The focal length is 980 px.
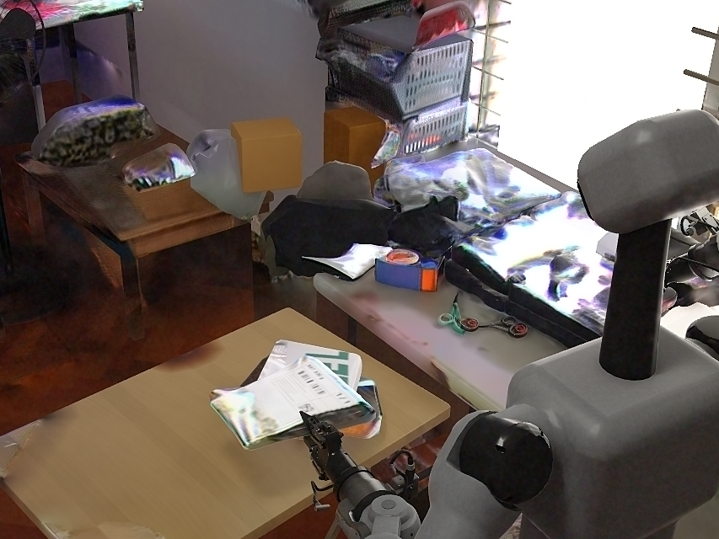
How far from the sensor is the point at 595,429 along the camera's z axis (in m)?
1.185

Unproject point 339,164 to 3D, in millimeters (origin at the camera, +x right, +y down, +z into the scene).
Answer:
(-50, -258, 2423)

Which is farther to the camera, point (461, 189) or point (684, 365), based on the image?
point (461, 189)

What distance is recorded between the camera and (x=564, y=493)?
1.236m

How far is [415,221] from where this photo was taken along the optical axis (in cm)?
240.2

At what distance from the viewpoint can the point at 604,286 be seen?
2.170 m

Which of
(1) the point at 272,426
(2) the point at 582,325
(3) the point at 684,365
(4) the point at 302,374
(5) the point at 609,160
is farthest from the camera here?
(2) the point at 582,325

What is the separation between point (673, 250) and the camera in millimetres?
2273

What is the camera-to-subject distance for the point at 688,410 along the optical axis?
1236 mm

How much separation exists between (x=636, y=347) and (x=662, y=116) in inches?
11.58

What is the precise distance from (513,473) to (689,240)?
1315mm

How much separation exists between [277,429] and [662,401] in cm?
69.3

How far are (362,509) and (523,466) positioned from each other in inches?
15.96

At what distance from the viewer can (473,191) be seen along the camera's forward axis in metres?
2.494

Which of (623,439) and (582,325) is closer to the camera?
(623,439)

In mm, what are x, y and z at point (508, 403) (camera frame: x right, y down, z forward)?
(197, 178, 1297)

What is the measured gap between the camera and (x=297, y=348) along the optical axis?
77.92 inches
